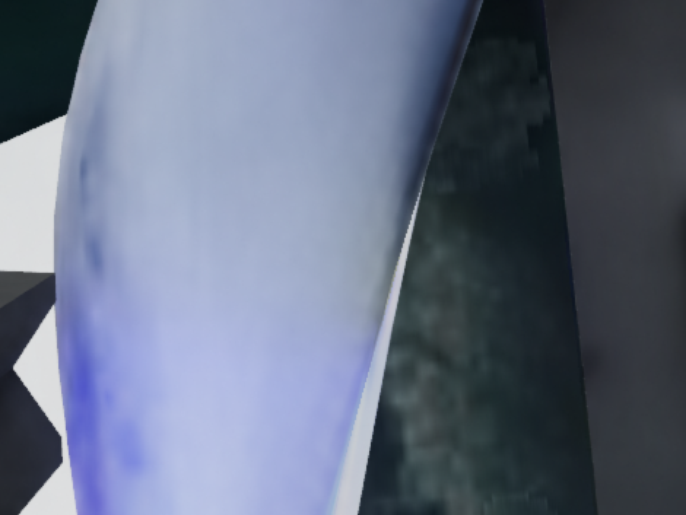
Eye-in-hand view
From the viewpoint of this photo, the packed bag located at 221,245 is 11 cm away.
From the viewpoint of this photo, the spot at pixel 92,193 is 12 cm away.
From the viewpoint of this photo, the spot at pixel 107,114 is 12 cm away.
From the viewpoint of this photo, the spot at pixel 161,485 is 11 cm away.
